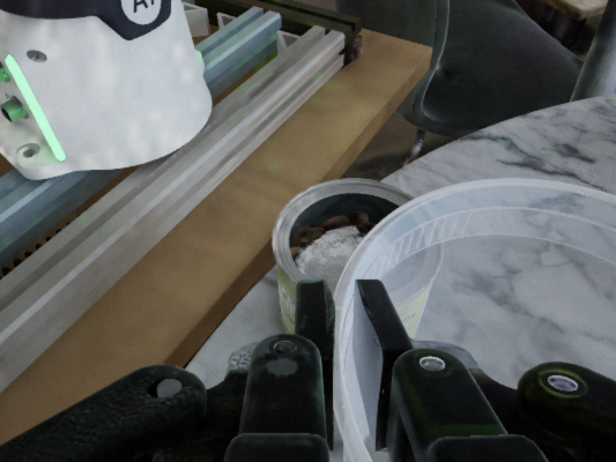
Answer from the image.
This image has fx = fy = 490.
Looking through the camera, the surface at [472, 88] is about 97.1 cm away.
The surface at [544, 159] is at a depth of 38.1 cm.
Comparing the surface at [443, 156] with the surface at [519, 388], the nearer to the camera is the surface at [519, 388].
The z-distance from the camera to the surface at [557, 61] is 99.0 cm.
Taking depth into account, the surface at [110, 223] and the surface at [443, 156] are 24.9 cm apart.
